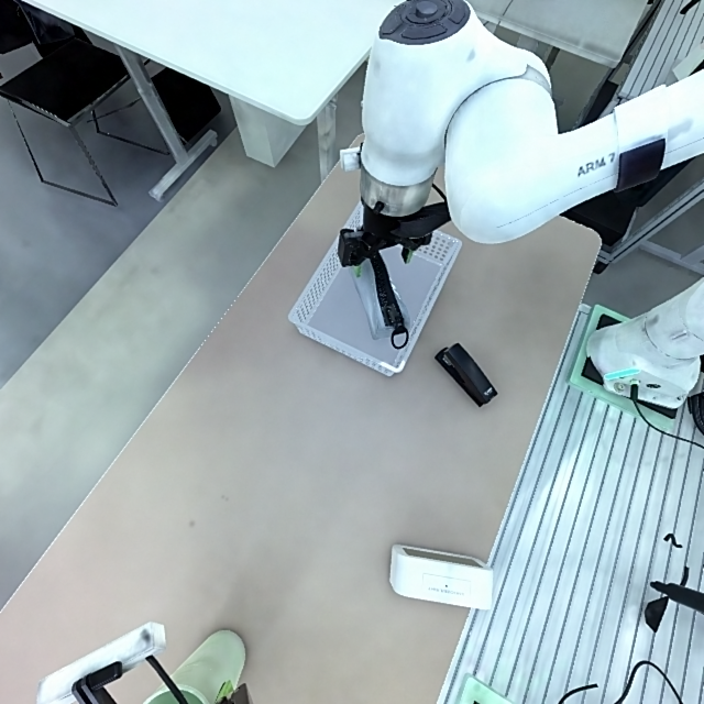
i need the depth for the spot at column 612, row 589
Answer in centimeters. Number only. 65
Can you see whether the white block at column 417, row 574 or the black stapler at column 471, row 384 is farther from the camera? black stapler
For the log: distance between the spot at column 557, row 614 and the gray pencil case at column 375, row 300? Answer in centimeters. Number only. 67
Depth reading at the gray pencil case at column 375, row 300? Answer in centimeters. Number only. 57
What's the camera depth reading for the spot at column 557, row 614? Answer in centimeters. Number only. 63
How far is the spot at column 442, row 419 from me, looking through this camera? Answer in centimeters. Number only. 60
